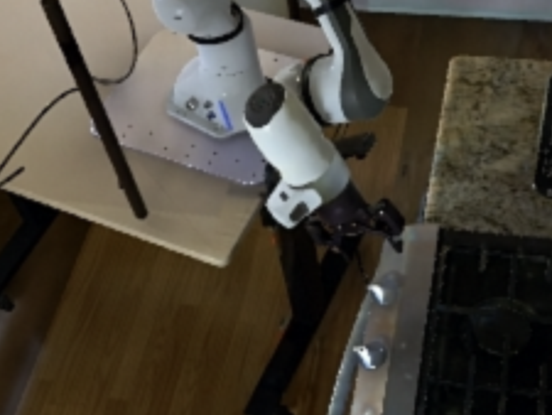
Given the spot at 494,212 and the spot at 165,67, return the one closer to the camera.
[1] the spot at 494,212
[2] the spot at 165,67
-> [1]
Which lies at a shorter distance from the camera: the stove grate seen at 425,379 or the spot at 69,217?
[1] the spot at 69,217
[2] the stove grate seen at 425,379
-> [2]
Depth check: which is nearer the camera, the spot at 217,303 or the stove burner seen at 518,330?
[1] the spot at 217,303
[2] the stove burner seen at 518,330
-> [2]
The spot at 136,141 is it farther from camera than the spot at 349,185?
[1] No
[2] Yes
-> [2]
dist the stove grate seen at 425,379 to the stove burner seen at 518,330?
[1] 0.6 feet
[2] 1.3 feet
-> [1]
Work out how far the spot at 160,293 is from the camera's viewpoint.
[1] 9.0 feet
[2] 4.2 feet
-> [1]
